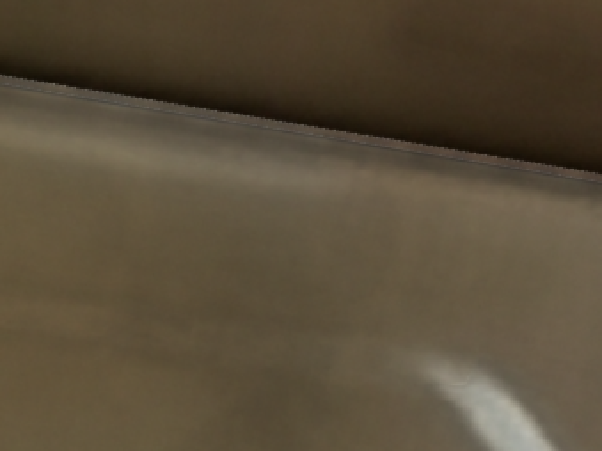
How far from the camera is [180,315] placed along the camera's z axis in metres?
0.164

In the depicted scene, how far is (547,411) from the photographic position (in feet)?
0.585

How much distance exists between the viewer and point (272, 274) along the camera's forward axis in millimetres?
161

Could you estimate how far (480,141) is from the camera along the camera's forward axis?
6.40 inches

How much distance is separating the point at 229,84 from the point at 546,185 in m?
0.044

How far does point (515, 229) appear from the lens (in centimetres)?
16.0

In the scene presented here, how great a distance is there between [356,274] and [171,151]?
1.25 inches

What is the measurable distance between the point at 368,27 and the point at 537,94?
26 millimetres

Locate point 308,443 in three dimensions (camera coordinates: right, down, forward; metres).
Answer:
(0.001, 0.033, 0.177)

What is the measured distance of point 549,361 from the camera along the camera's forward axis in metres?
0.173

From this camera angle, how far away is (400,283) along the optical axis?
0.536 ft

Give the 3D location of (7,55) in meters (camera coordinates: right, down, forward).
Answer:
(-0.038, -0.022, 0.149)

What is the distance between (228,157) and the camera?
0.493 feet

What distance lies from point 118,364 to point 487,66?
66 mm

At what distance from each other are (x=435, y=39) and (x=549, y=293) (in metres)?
0.040

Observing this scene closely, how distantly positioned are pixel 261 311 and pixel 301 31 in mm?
40

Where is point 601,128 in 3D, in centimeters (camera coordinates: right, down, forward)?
(4.1, -1.3, 16.3)

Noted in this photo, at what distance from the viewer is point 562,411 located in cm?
17.9
